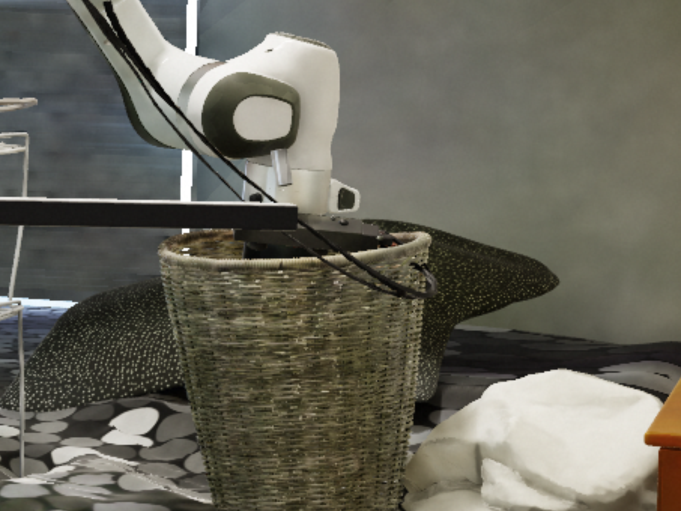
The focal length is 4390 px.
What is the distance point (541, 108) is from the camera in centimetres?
587.9

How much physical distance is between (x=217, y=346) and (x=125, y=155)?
1.613m

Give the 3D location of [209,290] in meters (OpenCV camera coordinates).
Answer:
(-0.130, 0.035, 4.362)

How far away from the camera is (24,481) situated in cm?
459.6

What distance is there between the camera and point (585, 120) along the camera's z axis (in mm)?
5871

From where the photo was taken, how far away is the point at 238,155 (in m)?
4.385

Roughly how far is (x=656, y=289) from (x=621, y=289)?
0.046m

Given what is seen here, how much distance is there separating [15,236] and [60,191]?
9.0 centimetres

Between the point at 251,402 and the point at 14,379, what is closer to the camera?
the point at 251,402

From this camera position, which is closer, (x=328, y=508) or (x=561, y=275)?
(x=328, y=508)

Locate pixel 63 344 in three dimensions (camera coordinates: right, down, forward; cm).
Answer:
(-32.6, 10.5, 517.0)

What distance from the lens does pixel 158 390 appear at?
5.065m

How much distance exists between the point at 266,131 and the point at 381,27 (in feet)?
5.025

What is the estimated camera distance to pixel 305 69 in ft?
14.498

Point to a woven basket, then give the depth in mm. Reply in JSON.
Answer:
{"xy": [385, 323], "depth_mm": 4378}

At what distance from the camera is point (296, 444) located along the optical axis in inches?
172.24

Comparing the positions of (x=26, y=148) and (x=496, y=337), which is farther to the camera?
(x=496, y=337)

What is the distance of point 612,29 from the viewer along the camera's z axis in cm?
585.0
